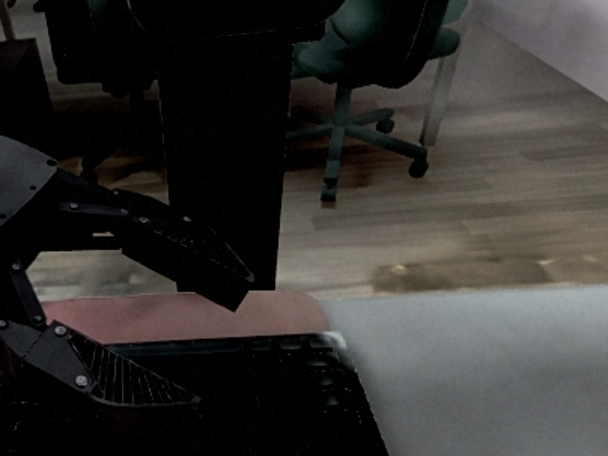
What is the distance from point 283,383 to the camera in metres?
0.39

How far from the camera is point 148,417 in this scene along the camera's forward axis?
19.1cm

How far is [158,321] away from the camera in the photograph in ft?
1.52

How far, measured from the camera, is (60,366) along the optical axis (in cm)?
18.0

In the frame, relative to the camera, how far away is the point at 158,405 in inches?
7.46

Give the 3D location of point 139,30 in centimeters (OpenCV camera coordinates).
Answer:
(-16.4, -19.2, 51.3)

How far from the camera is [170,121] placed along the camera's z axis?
0.61 meters

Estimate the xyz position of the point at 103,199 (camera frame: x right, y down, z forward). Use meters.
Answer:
(-0.107, -0.017, 0.265)

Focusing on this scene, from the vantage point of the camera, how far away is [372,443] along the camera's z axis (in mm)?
367

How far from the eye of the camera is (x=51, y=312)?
0.46 m

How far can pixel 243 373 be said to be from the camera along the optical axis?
396mm

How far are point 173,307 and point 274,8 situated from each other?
0.26 metres

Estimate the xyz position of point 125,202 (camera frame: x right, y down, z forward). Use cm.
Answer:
(-9.4, -1.5, 26.3)
